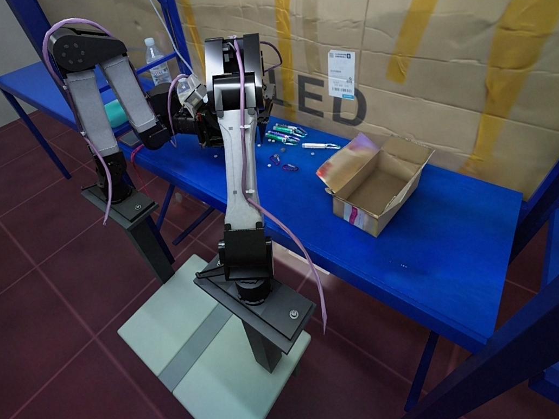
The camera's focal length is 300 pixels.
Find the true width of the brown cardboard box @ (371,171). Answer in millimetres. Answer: Around 186 mm.
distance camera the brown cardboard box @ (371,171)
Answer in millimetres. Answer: Around 775 mm.
